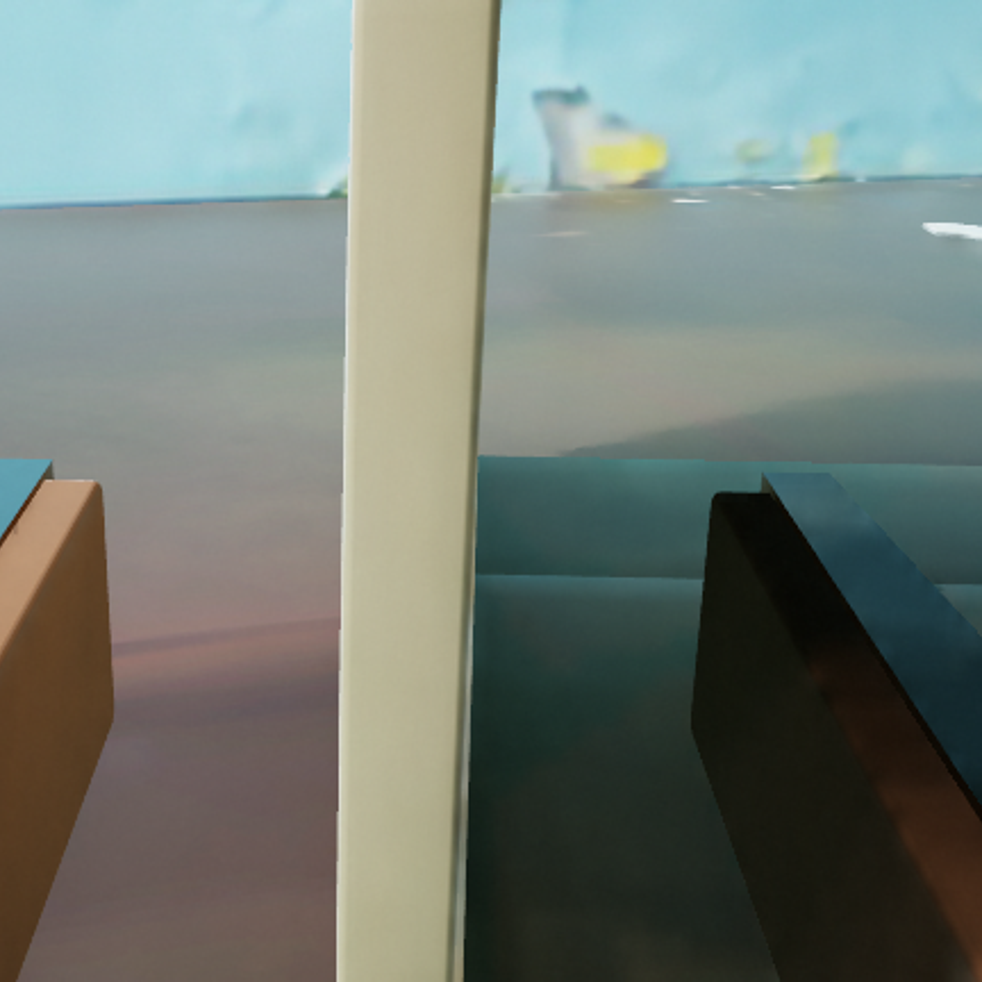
1. Does the ray from the fingers go within 0.02m of the surface at [514, 974]?
No.
2. The surface at [576, 80], relative to the gripper: left side or right side?
Right.
3. Robot self-check: advance 0.22m in gripper direction; still short of the surface at [576, 80]?
Yes.
4. On which side, left or right, of the fingers is the surface at [723, 78]?
Right.
5. What is the depth value of the surface at [514, 974]?
0.118m.
6. I want to know how far the surface at [723, 78] is from the camera.
0.490m.
